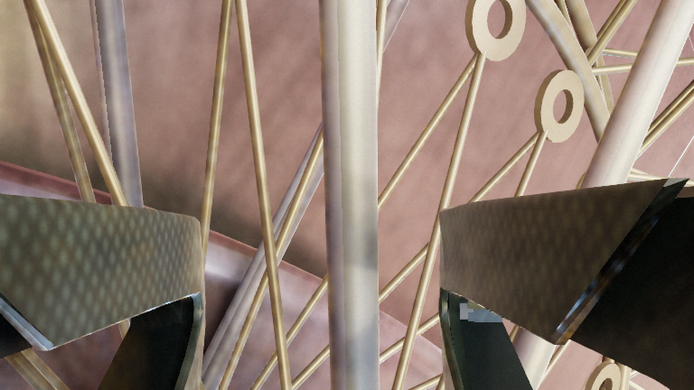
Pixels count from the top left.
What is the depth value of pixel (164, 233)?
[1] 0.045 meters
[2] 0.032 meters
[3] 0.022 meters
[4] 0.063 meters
[4]
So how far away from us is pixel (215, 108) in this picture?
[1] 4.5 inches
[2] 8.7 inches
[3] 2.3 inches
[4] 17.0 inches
[1]
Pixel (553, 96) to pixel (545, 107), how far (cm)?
0.4 centimeters
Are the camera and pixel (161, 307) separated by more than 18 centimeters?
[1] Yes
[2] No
[2]
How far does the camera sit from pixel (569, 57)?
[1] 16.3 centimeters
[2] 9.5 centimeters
[1]
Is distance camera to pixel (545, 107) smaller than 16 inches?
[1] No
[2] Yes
[2]
